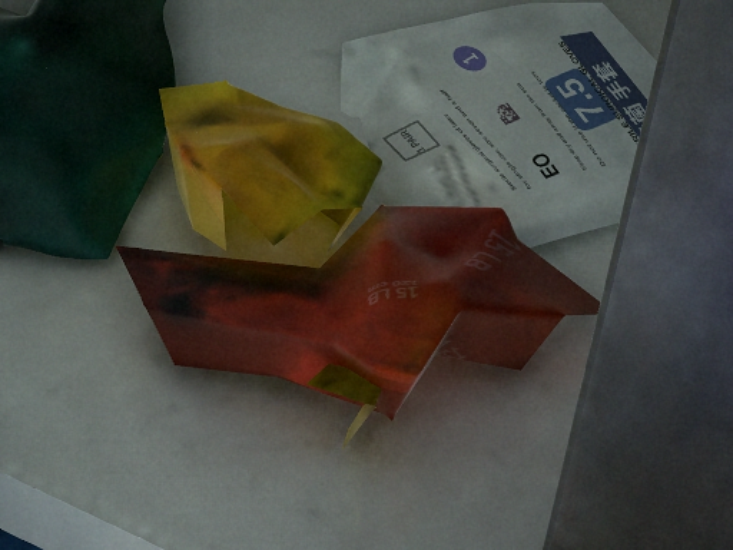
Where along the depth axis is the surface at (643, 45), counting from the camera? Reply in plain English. Roughly 1039 millimeters.
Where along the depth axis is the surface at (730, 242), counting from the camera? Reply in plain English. Roughly 482 millimeters.
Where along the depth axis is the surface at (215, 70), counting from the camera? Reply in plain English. Roughly 1004 millimeters.
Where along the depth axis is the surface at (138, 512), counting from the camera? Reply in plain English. Roughly 851 millimeters.
